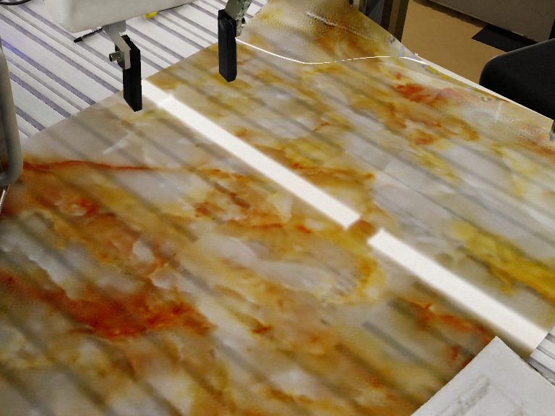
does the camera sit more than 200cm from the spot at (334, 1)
no
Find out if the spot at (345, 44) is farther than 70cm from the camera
yes
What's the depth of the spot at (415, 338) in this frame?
78.4cm
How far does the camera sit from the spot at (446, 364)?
76.3cm
